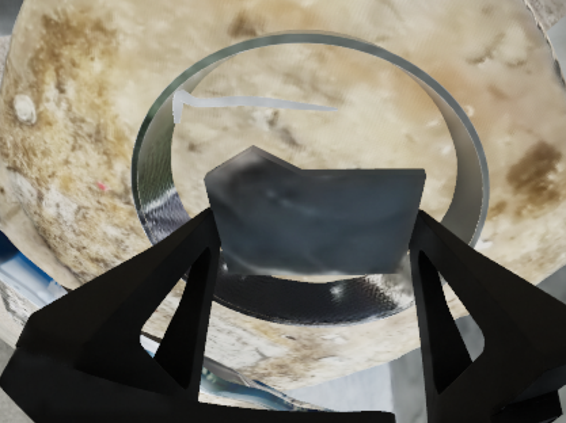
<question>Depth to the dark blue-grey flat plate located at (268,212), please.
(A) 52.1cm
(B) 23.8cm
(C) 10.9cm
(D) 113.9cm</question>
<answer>(C) 10.9cm</answer>
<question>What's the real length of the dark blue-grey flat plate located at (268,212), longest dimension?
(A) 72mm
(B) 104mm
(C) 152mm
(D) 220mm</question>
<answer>(A) 72mm</answer>
